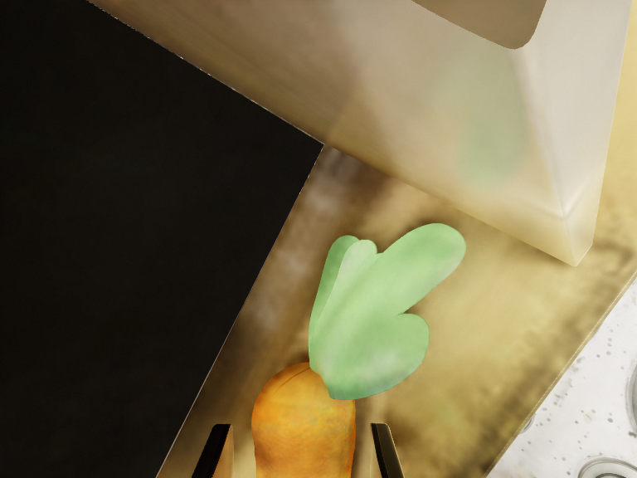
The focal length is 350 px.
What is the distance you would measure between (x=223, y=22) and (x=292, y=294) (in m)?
0.151

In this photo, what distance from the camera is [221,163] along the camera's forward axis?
0.477 ft

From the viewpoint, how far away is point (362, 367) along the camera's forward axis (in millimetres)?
107

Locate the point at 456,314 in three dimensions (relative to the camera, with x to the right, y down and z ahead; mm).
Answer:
(51, 28, 129)

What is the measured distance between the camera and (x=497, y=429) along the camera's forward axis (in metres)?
0.117

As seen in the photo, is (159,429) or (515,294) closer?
(515,294)

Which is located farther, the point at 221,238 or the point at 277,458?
the point at 221,238

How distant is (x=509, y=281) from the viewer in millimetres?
121

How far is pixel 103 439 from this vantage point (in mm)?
177

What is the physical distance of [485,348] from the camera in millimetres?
122

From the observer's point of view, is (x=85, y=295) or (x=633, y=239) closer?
(x=633, y=239)

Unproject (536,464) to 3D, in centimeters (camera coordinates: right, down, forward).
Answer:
(19.0, 19.6, 30.5)

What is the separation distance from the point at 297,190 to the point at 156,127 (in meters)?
0.078

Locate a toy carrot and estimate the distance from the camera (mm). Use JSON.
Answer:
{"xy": [311, 407], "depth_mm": 118}

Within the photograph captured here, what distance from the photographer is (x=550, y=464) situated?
29.9cm

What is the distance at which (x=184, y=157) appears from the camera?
13.3cm

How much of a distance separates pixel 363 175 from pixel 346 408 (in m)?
0.098

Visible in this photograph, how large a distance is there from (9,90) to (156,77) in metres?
0.038
